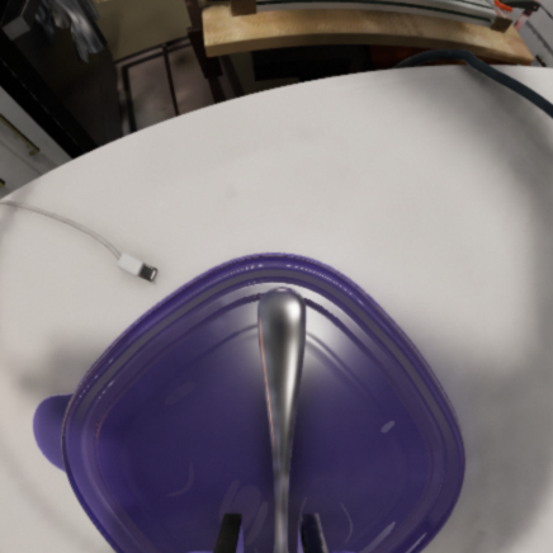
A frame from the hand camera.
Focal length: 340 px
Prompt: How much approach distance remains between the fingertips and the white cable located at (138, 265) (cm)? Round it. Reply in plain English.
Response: The gripper's remaining advance to be level with the white cable located at (138, 265) is 1 centimetre.

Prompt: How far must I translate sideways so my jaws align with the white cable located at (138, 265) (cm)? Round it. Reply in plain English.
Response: Relative to the jaws, the side-to-side position of the white cable located at (138, 265) is 6 centimetres to the left.

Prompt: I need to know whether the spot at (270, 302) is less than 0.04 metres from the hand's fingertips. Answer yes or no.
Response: No

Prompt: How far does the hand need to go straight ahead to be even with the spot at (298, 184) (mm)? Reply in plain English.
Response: The approach-axis offset between the TCP and the spot at (298, 184) is 18 millimetres.

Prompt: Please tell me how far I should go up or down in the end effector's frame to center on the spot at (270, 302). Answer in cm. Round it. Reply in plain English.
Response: The gripper's vertical error to the spot at (270, 302), expressed in its own frame, is 10 centimetres up.

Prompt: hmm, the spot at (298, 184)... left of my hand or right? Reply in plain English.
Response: In this image, the spot at (298, 184) sits on the gripper's right.

